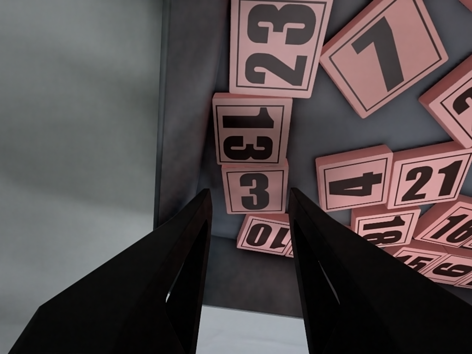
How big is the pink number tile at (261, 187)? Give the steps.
Actual size ~ 3.0 cm
Opposite edges: (224, 191), (287, 185)
Apparent size = sqrt((287 - 224)**2 + (191 - 185)**2) = 63 px
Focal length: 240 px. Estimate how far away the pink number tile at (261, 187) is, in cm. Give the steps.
Depth = focal length * actual size / apparent size = 240 * 3.0 / 63 = 11.4 cm
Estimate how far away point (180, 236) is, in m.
0.070
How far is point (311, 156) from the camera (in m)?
0.110
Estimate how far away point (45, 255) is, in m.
0.172
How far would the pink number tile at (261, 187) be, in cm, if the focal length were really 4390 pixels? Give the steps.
Depth = focal length * actual size / apparent size = 4390 * 3.0 / 63 = 209.0 cm
